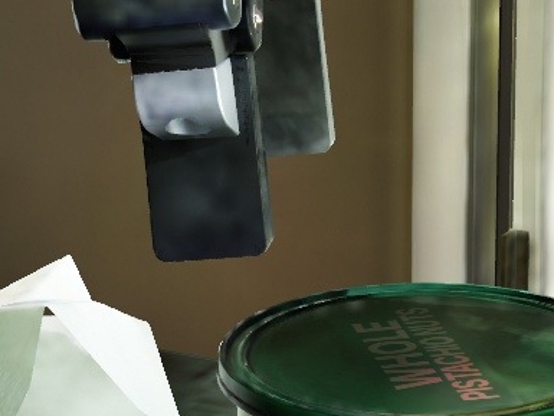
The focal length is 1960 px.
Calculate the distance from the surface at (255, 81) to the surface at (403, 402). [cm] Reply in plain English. The real-world distance between the surface at (255, 81) and the surface at (403, 402) is approximately 7.3 cm.
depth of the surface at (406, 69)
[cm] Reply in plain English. In this image, the depth of the surface at (406, 69) is roughly 217.2 cm.
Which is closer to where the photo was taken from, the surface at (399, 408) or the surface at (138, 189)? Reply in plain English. Of the surface at (399, 408) and the surface at (138, 189), the lower depth value goes to the surface at (399, 408).
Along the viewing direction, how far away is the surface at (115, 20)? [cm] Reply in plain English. The camera is separated from the surface at (115, 20) by 33.2 cm.
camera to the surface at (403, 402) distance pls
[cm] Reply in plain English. The surface at (403, 402) appears at a camera distance of 38.8 cm.
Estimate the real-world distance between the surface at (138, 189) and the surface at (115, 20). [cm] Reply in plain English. The actual distance between the surface at (138, 189) and the surface at (115, 20) is close to 204.6 cm.
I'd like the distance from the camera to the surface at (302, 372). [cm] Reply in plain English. The estimated depth of the surface at (302, 372) from the camera is 40.6 cm.
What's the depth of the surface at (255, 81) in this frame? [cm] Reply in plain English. Along the camera's viewing axis, the surface at (255, 81) is 36.2 cm out.
